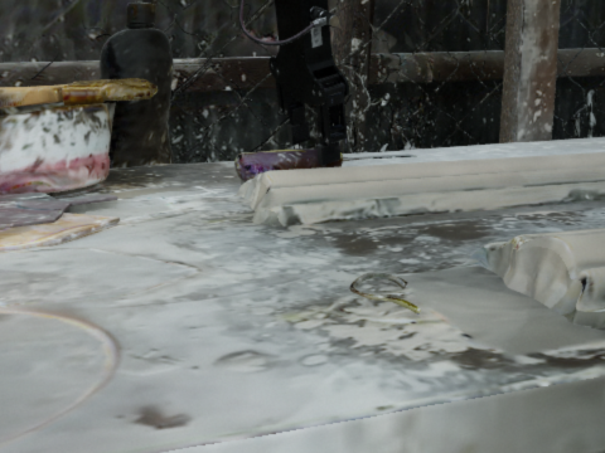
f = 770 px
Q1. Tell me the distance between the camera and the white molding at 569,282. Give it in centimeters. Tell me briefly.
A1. 33.3 cm.

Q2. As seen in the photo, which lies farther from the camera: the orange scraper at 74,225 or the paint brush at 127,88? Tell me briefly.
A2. Farther: the paint brush

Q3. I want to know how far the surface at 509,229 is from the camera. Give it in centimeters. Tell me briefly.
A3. Its depth is about 48.2 cm.

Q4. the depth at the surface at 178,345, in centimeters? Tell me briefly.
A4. Roughly 30.4 cm from the viewpoint.

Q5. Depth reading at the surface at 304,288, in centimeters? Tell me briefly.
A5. I'd say 37.2 cm.

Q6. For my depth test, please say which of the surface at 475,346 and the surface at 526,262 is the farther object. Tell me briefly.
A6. It's the surface at 526,262.

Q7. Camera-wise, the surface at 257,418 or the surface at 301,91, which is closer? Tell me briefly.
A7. The surface at 257,418 is closest.

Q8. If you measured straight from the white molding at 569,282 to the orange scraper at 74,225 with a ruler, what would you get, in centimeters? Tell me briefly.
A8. Somewhere around 30.5 cm.

